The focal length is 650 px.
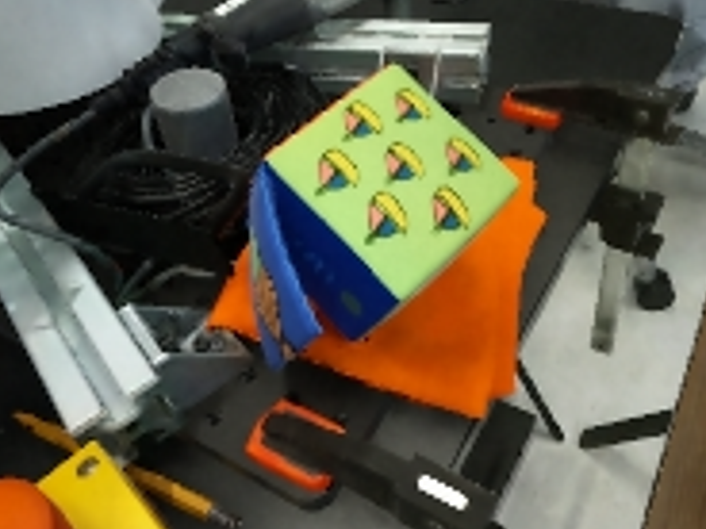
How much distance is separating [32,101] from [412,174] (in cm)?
25.2

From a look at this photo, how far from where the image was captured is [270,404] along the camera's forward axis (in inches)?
11.72

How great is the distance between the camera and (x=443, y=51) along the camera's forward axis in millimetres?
409

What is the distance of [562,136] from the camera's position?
1.366ft

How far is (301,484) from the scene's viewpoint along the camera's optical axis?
0.877 feet

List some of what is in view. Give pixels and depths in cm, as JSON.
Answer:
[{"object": "colorful toy cube", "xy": [416, 212], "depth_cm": 24.5}]

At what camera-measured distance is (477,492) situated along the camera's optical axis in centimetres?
22.6

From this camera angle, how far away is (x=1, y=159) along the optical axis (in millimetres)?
387

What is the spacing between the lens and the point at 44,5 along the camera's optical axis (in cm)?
35.2

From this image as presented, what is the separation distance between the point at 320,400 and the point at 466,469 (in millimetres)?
735

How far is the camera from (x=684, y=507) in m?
0.261

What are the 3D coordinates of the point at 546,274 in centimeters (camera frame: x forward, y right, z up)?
(34.2, 10.3, -0.5)

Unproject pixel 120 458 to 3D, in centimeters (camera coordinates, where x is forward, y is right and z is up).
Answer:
(28.1, -9.8, -8.2)
